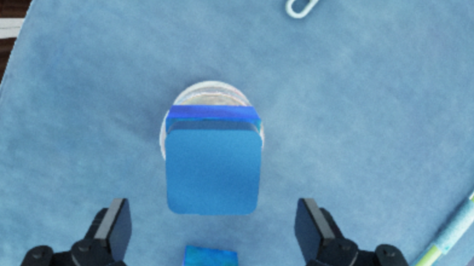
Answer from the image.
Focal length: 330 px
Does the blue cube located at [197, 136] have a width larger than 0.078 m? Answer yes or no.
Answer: no
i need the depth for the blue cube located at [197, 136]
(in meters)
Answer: 0.192
